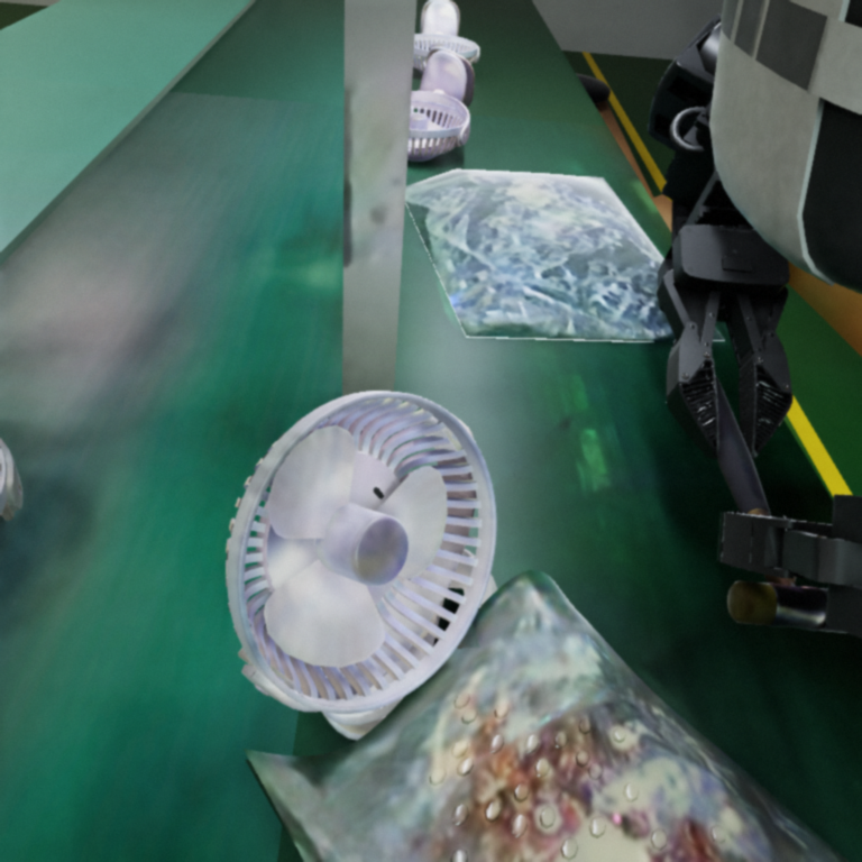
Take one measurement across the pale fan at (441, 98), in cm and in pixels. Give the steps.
True size ~ 16.3 cm
Endpoints: (436, 157), (446, 49)
Apparent size = sqrt((446 - 436)**2 + (157 - 49)**2) = 108 px
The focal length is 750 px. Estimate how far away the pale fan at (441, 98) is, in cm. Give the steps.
Distance = focal length * true size / apparent size = 750 * 16.3 / 108 = 113.2 cm
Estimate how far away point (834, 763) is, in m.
0.411
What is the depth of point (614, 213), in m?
0.932
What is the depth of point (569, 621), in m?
0.427
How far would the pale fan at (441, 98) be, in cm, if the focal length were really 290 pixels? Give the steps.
Distance = focal length * true size / apparent size = 290 * 16.3 / 108 = 43.8 cm
